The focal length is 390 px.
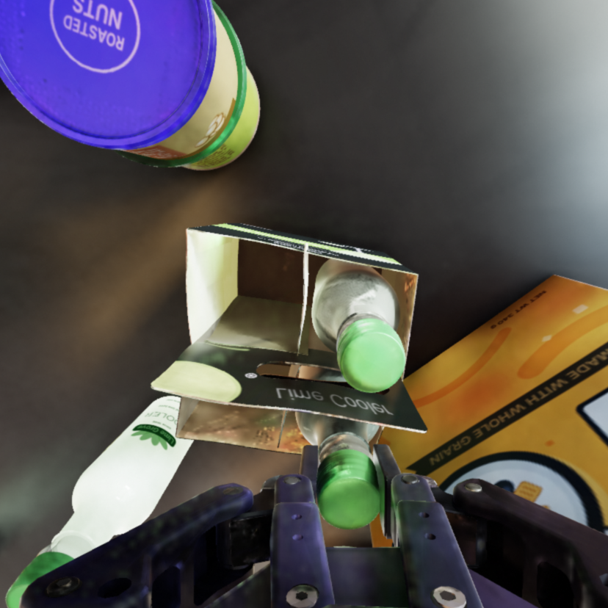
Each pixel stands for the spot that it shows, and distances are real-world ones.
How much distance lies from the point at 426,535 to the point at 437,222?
246 millimetres

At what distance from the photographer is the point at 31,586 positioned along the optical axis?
0.074 m

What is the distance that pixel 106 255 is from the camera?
31.0 centimetres

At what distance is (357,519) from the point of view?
0.141m

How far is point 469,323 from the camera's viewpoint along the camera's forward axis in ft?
0.992

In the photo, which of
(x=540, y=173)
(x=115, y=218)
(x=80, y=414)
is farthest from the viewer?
(x=80, y=414)

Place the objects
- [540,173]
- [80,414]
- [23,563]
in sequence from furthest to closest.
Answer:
[23,563]
[80,414]
[540,173]

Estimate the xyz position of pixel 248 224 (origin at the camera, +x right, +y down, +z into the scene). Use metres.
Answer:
(-0.040, -0.059, 0.298)

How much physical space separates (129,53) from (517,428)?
0.243m

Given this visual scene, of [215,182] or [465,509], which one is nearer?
[465,509]

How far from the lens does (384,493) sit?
0.127 metres

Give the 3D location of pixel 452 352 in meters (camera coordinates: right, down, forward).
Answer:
(0.118, 0.039, 0.296)

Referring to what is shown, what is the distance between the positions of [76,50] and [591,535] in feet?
0.761

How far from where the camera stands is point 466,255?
291 millimetres

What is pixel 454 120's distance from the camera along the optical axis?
273mm

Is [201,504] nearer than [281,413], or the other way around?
[201,504]

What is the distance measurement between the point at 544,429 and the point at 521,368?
0.055m

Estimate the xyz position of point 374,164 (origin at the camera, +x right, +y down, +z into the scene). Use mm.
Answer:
(52, -99, 283)

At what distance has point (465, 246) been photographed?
29.0cm

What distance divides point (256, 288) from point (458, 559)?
0.823ft

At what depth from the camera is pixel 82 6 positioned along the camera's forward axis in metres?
0.159

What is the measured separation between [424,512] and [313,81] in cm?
27.5
